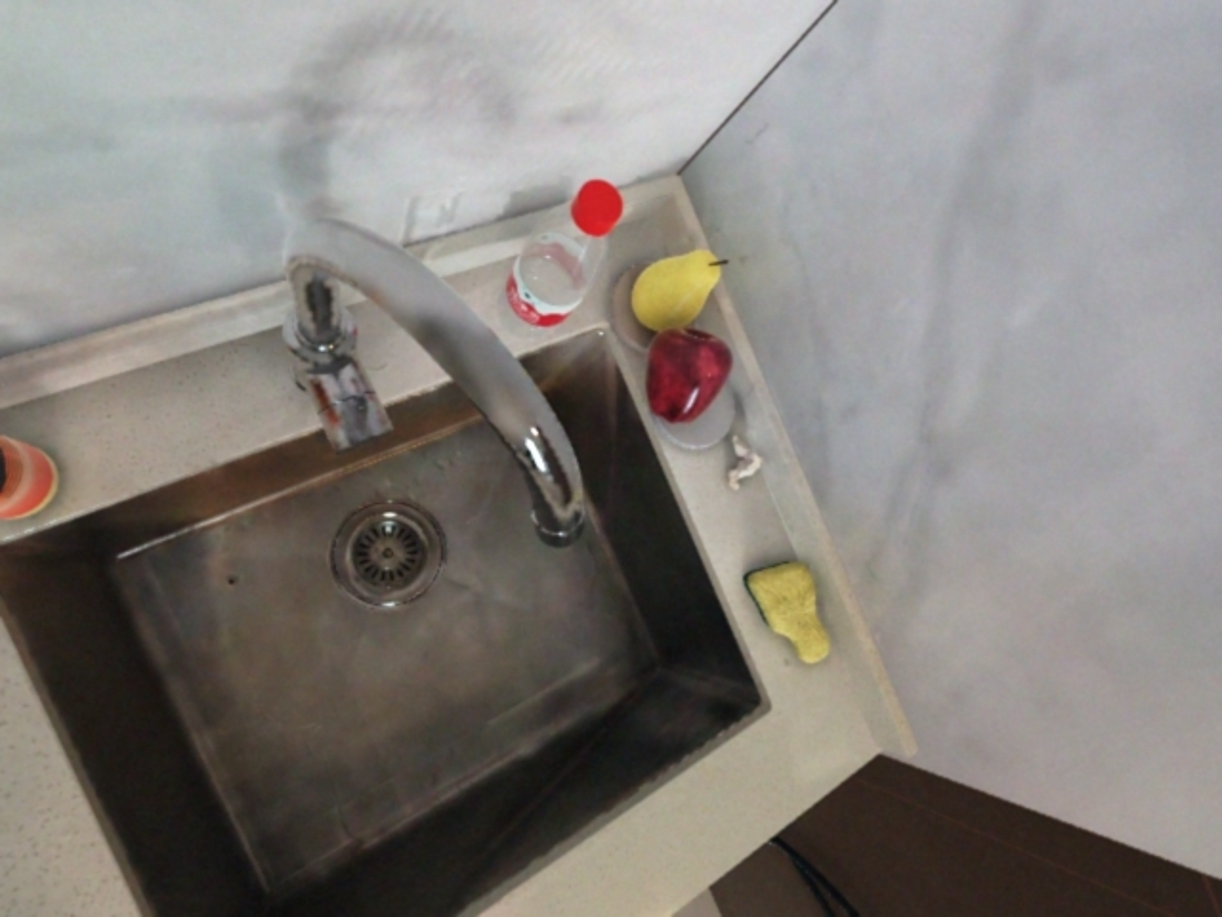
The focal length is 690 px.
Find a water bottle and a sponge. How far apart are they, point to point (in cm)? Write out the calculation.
Water bottle: pixel (562, 277), depth: about 47.8 cm
Sponge: pixel (797, 616), depth: about 66.0 cm
Gap across the image: about 35.0 cm
Depth gap = 66.0 - 47.8 = 18.2 cm
Total distance = sqrt(gap across the image^2 + depth gap^2) = sqrt(35.0^2 + 18.2^2) = 39.4 cm
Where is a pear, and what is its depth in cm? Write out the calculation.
Pixel: (657, 300)
Edge pixels: (649, 327), (695, 250)
Span in the image = sqrt((695 - 649)^2 + (327 - 250)^2) = 90 px
Actual span: about 7.9 cm
Depth = focal length * actual span / span in the image = 690 * 7.9 / 90 = 60.6 cm
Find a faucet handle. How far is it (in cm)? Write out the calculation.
Pixel: (361, 423)
Edge pixels: (328, 435), (383, 410)
Span in the image = sqrt((383 - 328)^2 + (435 - 410)^2) = 60 px
Actual span: about 4.1 cm
Depth = focal length * actual span / span in the image = 690 * 4.1 / 60 = 47.1 cm
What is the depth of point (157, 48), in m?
0.256
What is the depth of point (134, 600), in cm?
65.6
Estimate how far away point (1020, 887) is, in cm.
61.4
